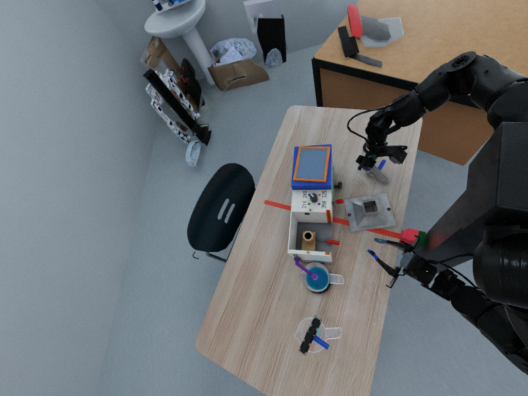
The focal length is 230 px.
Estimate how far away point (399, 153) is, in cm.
73.8
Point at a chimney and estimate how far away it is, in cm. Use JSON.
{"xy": [373, 217], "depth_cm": 85.8}
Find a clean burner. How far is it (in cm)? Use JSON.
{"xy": [376, 170], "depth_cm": 88.0}
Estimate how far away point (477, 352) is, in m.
1.176
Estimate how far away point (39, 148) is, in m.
1.512
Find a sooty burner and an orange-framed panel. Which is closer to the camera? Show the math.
Sooty burner: pixel (315, 325), depth ≈ 69.5 cm
Orange-framed panel: pixel (304, 170), depth ≈ 80.7 cm
Compare the depths: 69.5 < 80.7
Closer to the camera: sooty burner
